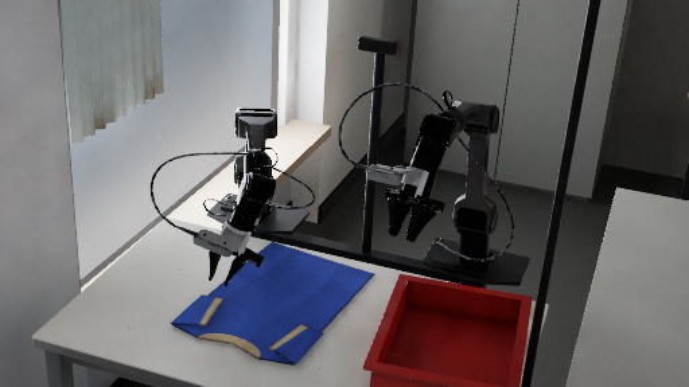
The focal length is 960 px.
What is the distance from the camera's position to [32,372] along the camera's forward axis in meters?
2.27

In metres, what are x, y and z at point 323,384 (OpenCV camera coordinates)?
(-0.041, 0.378, 1.891)

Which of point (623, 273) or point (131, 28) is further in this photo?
point (131, 28)

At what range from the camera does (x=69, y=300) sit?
235.9cm

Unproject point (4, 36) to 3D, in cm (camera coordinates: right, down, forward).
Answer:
(-68.5, -31.6, 193.5)

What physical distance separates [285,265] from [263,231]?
21.6 cm

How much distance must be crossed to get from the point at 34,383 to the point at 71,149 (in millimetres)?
644

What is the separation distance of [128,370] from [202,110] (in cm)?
150.2

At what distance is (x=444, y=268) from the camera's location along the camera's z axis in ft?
7.70

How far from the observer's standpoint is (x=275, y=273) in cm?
225.3

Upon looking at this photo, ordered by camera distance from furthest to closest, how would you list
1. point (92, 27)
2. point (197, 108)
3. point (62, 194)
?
point (197, 108) > point (92, 27) > point (62, 194)

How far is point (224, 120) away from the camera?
3464 millimetres

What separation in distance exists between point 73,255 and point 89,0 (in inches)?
24.84

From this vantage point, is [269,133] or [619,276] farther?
[619,276]

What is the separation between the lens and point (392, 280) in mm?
2264

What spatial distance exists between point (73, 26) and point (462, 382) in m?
1.26

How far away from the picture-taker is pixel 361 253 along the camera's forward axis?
2.49 meters

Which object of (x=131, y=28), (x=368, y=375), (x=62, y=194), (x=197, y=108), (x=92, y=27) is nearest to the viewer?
(x=368, y=375)

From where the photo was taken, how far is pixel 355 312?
213.1cm

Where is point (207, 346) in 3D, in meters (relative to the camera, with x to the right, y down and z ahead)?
(-0.283, 0.316, 1.988)

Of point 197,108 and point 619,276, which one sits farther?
point 197,108

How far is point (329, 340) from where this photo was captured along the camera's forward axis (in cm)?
202.8

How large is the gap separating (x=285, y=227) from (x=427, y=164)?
0.71m
